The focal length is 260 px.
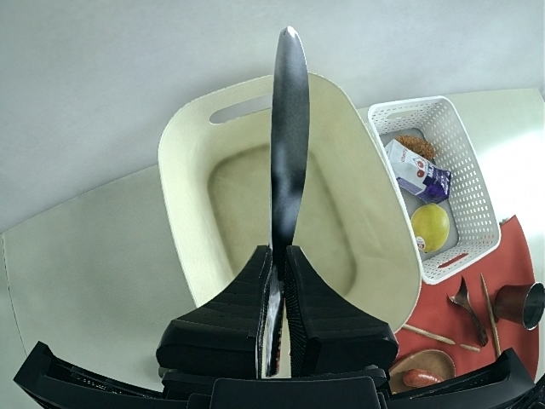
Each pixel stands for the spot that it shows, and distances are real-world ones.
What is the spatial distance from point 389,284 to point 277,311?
14.7 cm

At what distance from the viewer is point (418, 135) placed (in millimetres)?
357

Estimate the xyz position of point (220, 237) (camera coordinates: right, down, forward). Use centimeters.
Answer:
(-6.5, 4.1, 32.0)

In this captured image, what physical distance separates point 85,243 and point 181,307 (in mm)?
186

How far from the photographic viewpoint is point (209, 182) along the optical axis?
0.34 m

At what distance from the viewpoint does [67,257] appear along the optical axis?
31.8 centimetres

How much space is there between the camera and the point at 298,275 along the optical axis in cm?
9.2

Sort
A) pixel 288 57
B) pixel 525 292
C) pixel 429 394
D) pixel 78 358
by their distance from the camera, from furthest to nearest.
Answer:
pixel 78 358
pixel 525 292
pixel 288 57
pixel 429 394

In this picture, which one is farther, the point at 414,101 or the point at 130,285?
the point at 130,285

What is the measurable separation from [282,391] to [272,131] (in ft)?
0.28

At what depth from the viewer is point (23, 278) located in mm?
308

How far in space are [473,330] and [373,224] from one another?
29.7cm

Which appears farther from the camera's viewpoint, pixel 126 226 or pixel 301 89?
pixel 126 226

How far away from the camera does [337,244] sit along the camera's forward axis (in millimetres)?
325

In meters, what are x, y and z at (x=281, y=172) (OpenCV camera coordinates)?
(0.004, -0.013, 0.103)

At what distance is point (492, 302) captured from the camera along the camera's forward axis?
303mm

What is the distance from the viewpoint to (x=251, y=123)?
27.9 centimetres
